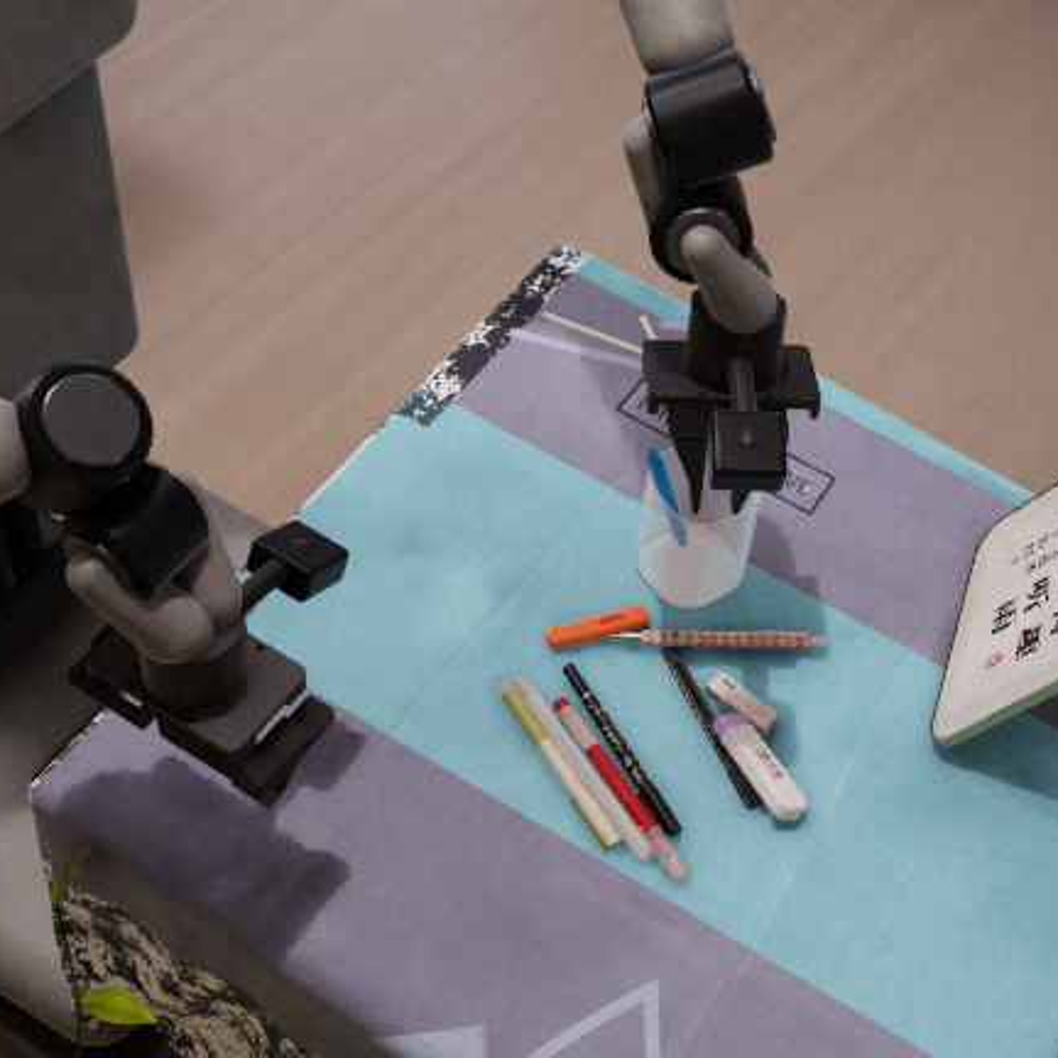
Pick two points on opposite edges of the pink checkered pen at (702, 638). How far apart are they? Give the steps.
True size: about 15.0 cm
Edges: (607, 637), (827, 641)
Size in pixels = sqrt((827 - 607)^2 + (641 - 637)^2) = 220 px
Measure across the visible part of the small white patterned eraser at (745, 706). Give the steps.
True size: about 5.3 cm
Edges: (710, 680), (772, 727)
Size in pixels = sqrt((772 - 710)^2 + (727 - 680)^2) = 78 px
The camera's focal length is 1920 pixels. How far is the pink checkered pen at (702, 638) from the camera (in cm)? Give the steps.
Distance = focal length * true size / size in pixels = 1920 * 15.0 / 220 = 130.9 cm
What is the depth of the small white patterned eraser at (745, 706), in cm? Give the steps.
Distance = focal length * true size / size in pixels = 1920 * 5.3 / 78 = 130.5 cm
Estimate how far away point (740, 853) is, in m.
1.21
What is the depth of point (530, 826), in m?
1.21
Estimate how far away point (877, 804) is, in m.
1.25
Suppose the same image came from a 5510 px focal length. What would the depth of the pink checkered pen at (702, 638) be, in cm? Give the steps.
Distance = focal length * true size / size in pixels = 5510 * 15.0 / 220 = 375.7 cm
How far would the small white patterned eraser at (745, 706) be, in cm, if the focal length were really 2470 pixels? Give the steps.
Distance = focal length * true size / size in pixels = 2470 * 5.3 / 78 = 167.8 cm
